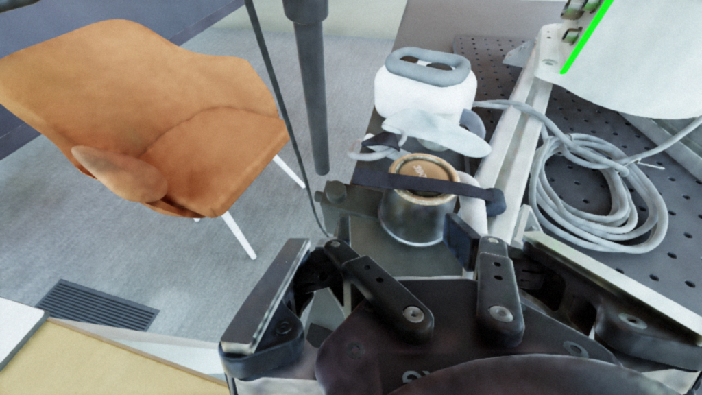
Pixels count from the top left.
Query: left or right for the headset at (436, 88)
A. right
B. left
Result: A.
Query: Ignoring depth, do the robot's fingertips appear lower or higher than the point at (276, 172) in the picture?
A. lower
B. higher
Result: A.
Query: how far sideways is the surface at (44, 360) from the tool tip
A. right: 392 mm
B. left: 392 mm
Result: B.
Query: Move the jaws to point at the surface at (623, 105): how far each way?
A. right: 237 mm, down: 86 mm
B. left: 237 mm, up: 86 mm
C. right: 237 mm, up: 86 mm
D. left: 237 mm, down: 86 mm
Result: C.
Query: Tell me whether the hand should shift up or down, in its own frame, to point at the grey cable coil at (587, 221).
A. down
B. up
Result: A.
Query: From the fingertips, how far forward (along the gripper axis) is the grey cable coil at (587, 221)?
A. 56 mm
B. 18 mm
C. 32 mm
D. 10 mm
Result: C.
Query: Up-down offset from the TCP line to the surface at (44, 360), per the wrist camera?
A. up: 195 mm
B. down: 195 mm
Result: B.
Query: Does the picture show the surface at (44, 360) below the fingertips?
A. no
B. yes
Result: B.
